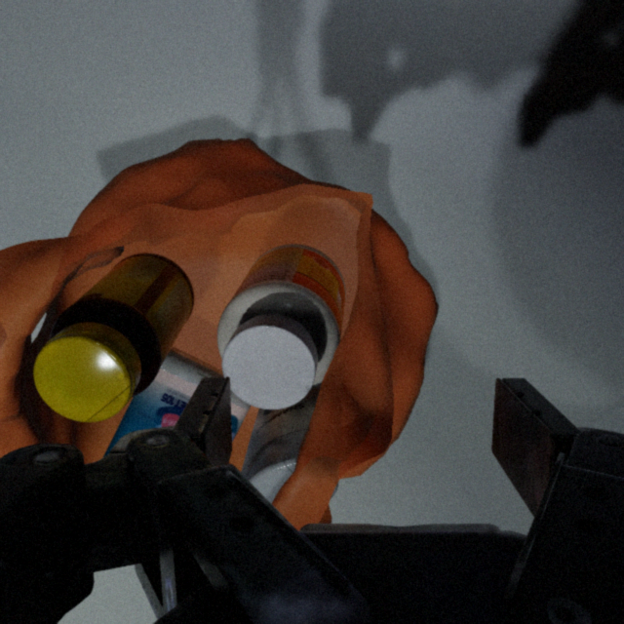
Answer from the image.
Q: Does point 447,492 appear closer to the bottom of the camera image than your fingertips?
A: Yes.
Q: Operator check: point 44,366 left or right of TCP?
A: Left, judging by the image.
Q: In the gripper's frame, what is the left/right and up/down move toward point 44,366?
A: The gripper should go 12.0 cm left and 1.3 cm down.
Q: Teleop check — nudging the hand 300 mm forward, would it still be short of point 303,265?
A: no
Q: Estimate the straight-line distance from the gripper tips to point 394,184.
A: It measures 17.9 cm.
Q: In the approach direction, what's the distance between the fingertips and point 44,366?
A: It's 7.4 cm.
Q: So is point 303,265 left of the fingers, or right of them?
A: Going by the photo, left.
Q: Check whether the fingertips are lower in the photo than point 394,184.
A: Yes.
